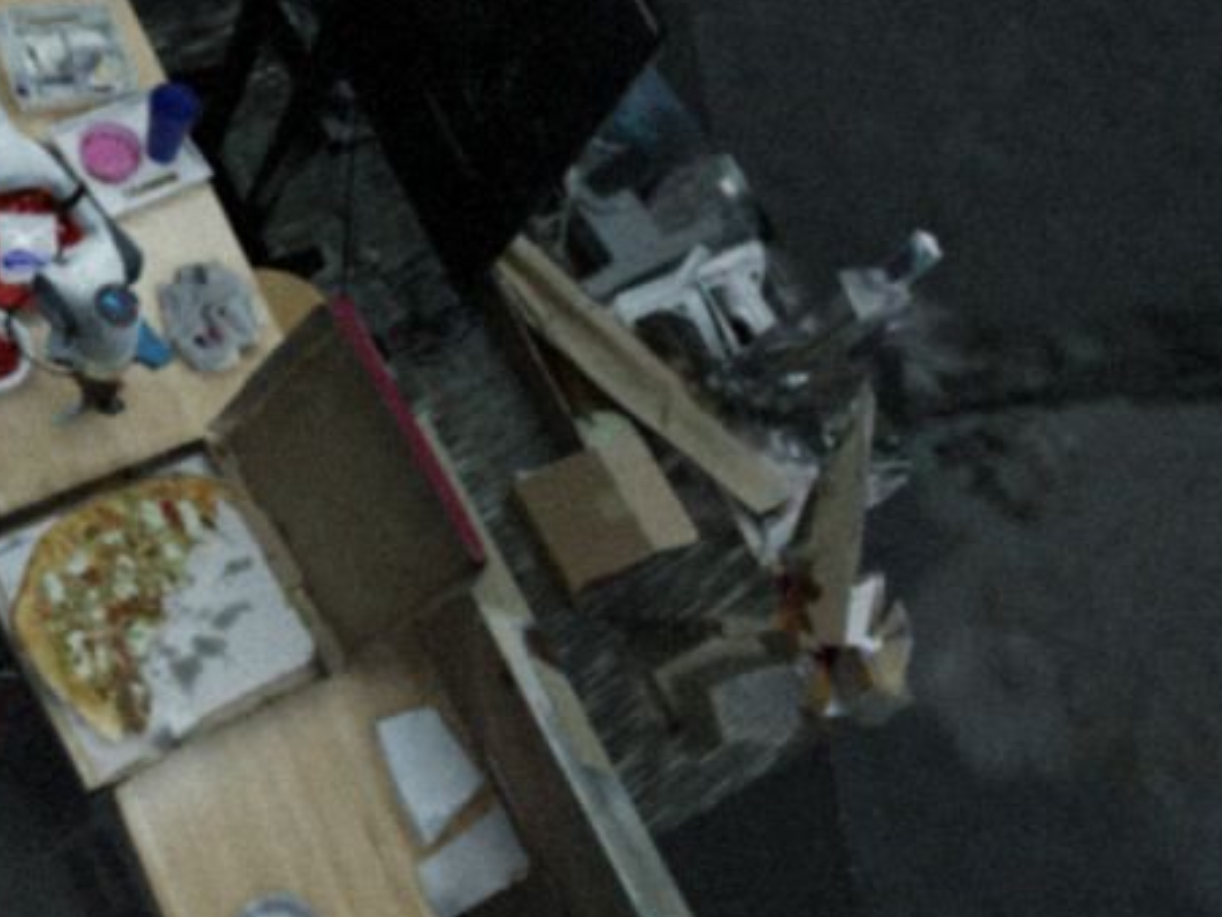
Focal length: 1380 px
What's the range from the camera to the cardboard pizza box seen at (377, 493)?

7.2 ft

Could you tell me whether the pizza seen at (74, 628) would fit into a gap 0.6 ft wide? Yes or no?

No

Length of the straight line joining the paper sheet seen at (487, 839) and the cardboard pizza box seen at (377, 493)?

2.1 ft

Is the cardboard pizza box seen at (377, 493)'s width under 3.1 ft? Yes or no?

Yes

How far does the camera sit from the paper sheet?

7.7 ft

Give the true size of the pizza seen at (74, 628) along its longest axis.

1.3 ft

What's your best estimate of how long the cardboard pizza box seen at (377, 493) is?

2.5 ft

